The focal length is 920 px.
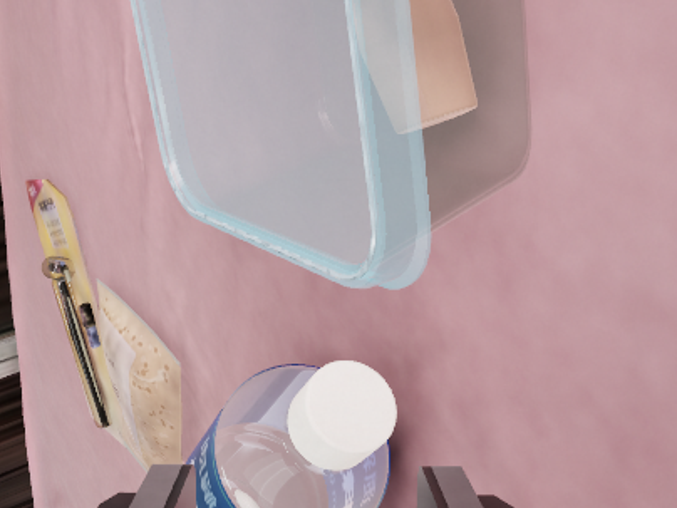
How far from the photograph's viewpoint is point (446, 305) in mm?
264

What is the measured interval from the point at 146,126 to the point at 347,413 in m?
0.209

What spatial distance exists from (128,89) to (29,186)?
0.824 ft

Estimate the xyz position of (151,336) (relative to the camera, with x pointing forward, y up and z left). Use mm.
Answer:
(487, -44, 100)

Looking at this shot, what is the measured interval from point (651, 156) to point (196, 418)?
0.346m

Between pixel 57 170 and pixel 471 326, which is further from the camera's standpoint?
pixel 57 170

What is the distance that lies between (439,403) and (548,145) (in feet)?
0.334

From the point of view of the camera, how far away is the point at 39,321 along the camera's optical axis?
76.8cm

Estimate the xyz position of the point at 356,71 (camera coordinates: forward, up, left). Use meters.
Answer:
(0.171, 0.034, -0.003)

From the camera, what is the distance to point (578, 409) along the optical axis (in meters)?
0.230

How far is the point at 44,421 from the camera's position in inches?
35.34

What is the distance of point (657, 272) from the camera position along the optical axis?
19.6 centimetres

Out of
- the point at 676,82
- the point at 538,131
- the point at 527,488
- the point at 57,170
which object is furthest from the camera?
the point at 57,170

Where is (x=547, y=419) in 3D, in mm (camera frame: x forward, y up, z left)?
(242, -43, -54)

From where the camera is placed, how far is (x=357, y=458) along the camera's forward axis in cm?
26.4

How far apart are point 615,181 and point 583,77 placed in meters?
0.023

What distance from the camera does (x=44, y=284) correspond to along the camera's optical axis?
706 mm

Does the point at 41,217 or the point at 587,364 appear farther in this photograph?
the point at 41,217

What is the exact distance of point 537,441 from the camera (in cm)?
24.8

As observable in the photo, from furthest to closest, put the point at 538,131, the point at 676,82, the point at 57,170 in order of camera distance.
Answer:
the point at 57,170, the point at 538,131, the point at 676,82

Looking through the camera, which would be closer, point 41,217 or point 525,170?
point 525,170

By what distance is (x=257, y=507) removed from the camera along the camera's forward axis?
0.278 m
